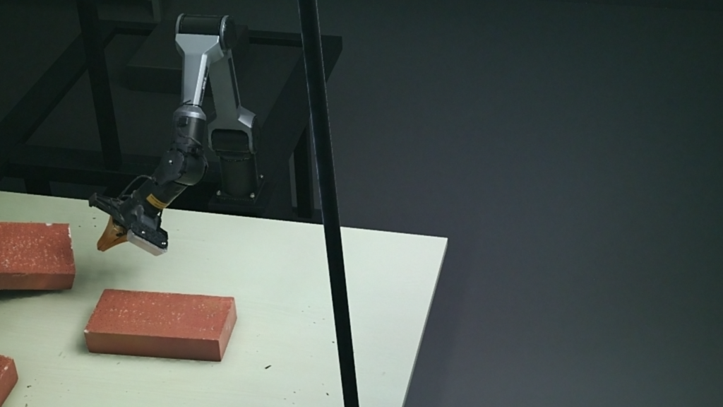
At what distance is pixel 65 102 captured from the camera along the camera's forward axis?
284.0 cm

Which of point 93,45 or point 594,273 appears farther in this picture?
point 594,273

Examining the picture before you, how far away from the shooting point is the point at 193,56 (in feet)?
6.870

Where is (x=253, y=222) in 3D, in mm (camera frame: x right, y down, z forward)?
(-217, 37, 2384)

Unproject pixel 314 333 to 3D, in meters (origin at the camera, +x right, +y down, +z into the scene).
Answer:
(-0.083, 0.229, 2.096)

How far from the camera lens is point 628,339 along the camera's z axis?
319.3cm

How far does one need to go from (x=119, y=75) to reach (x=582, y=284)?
1.414 metres

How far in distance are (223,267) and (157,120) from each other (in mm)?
621

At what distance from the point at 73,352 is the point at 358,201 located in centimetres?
178.9

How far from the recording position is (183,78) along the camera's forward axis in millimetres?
2093

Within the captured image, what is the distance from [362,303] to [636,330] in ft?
4.279

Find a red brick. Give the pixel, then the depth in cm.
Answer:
[202,329], 203.6 cm

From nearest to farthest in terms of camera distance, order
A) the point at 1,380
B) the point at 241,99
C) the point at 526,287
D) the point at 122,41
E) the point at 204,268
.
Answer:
the point at 1,380, the point at 204,268, the point at 241,99, the point at 122,41, the point at 526,287

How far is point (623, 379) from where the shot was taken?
3065 mm

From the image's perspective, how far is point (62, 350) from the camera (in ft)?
6.813

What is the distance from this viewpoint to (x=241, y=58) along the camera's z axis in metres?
2.978

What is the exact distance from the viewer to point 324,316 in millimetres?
2134

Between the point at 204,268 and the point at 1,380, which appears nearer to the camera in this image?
the point at 1,380
